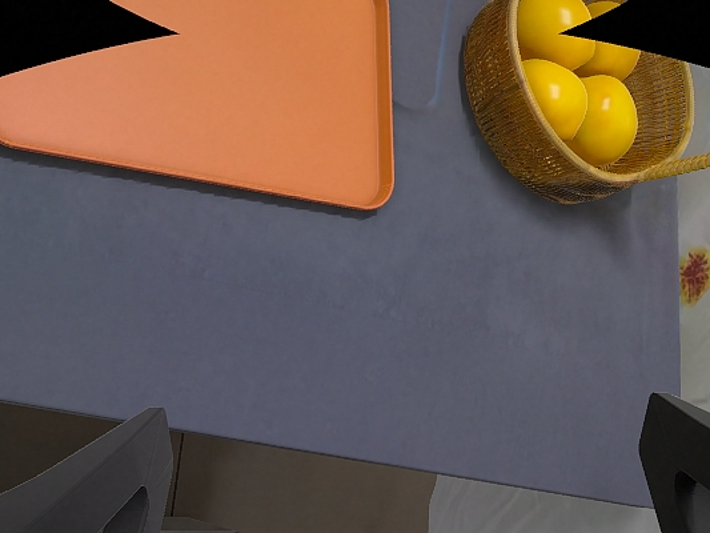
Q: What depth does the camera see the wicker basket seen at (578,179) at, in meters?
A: About 0.601 meters.
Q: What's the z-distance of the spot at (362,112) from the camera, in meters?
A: Roughly 0.560 meters from the viewpoint.
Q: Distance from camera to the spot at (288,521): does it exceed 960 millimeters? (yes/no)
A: Yes.
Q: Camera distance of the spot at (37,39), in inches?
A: It's about 0.6 inches away.
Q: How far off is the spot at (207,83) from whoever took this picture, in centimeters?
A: The camera is 48.7 centimeters from the spot at (207,83).
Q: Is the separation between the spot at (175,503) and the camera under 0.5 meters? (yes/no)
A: No.
